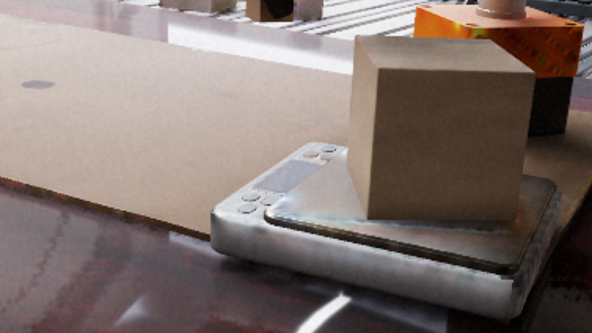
Identify whichever of the point at (267, 186) and the large wooden block @ (446, 115) lies farther from the camera. -> The point at (267, 186).
Which is more close to camera, the point at (244, 212) or the point at (5, 175)? -> The point at (244, 212).
Is it the case that the point at (377, 250) lies farther from the camera than the point at (297, 2)? Write 1 for yes and 0 for no. -> 0
what is distance of the point at (297, 237) to the camera
In millimeters, please. -> Approx. 327 mm.
What's the depth to the digital scale @ (475, 263) (millimeters)? -> Approx. 301 mm.
What is the depth value of the point at (393, 120) (millimeters)? -> Approx. 315 mm.
